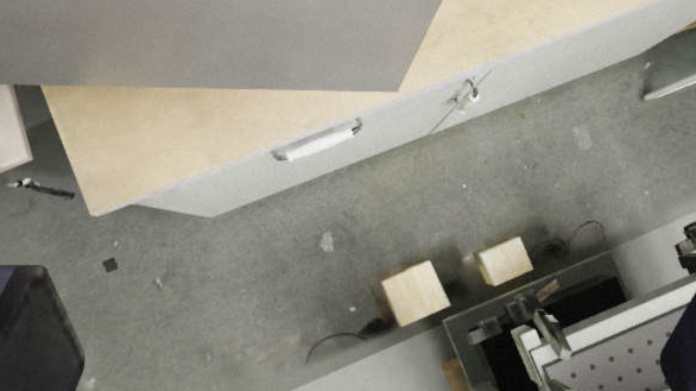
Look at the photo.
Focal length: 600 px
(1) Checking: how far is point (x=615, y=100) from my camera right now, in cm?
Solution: 170 cm
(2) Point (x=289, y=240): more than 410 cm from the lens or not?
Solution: no
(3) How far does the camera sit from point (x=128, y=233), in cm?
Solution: 162 cm
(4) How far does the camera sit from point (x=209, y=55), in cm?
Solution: 34 cm
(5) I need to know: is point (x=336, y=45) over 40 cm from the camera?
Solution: no
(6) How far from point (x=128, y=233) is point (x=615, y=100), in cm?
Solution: 140 cm
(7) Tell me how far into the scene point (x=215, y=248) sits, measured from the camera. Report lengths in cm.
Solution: 163 cm
